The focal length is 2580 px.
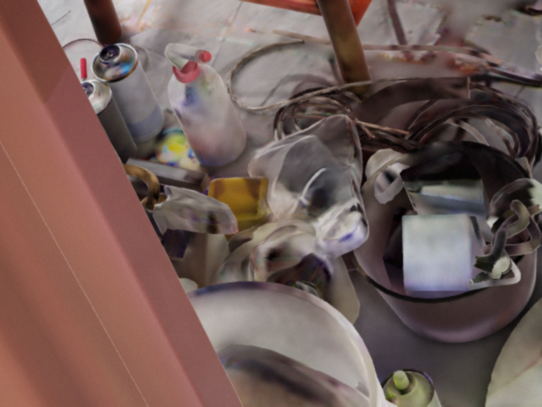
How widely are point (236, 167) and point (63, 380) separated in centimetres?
109.5

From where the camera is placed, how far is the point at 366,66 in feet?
10.765

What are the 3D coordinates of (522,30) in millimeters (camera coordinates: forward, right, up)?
(3291, 321, 221)

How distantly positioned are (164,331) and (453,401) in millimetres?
1045

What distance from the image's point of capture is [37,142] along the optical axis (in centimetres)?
182.1

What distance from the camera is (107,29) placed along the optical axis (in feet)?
11.278

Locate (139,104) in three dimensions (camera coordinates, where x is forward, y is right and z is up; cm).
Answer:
(329.1, -16.8, 12.6)

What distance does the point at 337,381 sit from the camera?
8.898ft

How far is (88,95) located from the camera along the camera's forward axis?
323.3 cm

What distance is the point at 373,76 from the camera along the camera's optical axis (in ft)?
10.854

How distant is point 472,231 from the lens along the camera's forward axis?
2996 millimetres

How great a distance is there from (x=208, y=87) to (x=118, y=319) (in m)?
1.191

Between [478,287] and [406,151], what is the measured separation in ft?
0.889

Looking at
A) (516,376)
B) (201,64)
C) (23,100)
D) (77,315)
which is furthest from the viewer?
(201,64)

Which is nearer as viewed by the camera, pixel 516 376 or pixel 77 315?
pixel 77 315

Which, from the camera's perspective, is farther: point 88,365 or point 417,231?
point 417,231

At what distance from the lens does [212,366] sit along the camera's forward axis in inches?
82.03

